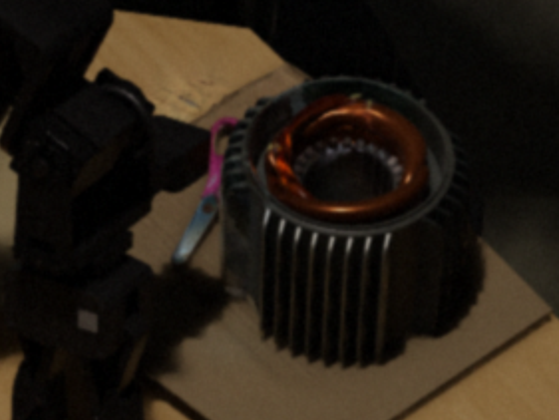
Distance of the grey motor stator seen at (307, 200) from the lens? (Unit: cm)
255
What is the true 3D distance from the grey motor stator seen at (307, 200) to the surface at (345, 160)? (Unit: cm)
9
Looking at this photo, is the surface at (528, 243) farther from the camera than the surface at (380, 379)?
Yes
How far off is the surface at (518, 42) from whoever took this picture? (Unit: cm)
384
In this image, is the surface at (382, 176) over 100 cm away from the camera?
Yes
